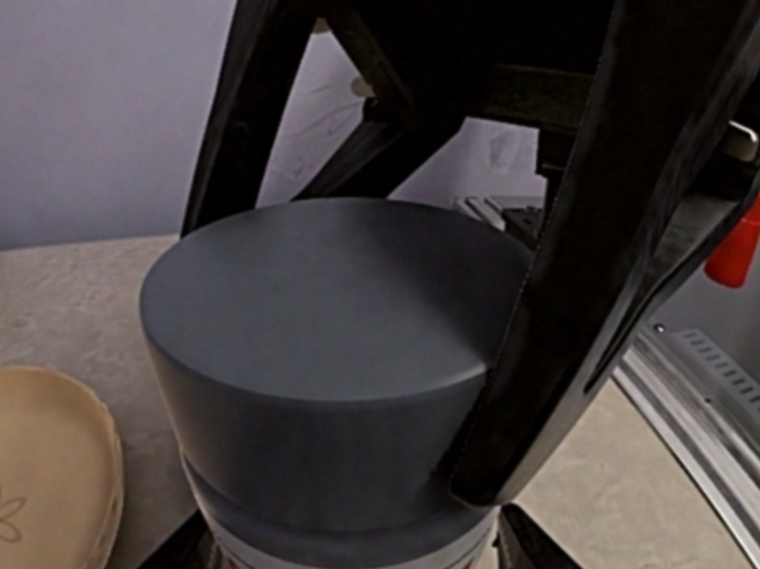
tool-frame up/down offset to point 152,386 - down: 0.084 metres
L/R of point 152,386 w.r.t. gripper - left
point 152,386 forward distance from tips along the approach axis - 0.151 metres
